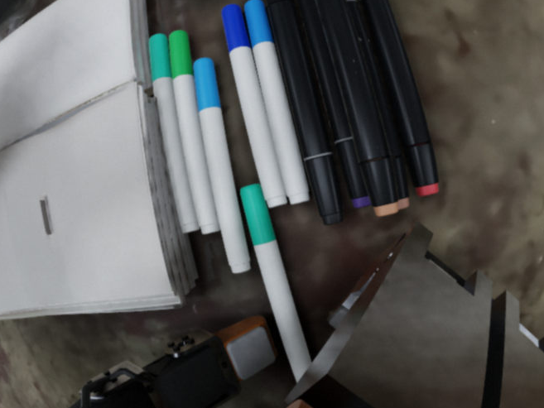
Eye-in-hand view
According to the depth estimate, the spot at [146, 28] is 0.196 m from the camera.
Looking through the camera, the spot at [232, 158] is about 0.198 m away.
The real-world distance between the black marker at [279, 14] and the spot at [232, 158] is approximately 0.087 m.
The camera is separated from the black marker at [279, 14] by 0.175 m.
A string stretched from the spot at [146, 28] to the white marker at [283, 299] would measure 0.187 m.
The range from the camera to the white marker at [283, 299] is 0.183 m.
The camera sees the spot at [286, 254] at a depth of 0.194 m.
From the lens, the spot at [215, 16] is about 0.199 m away.
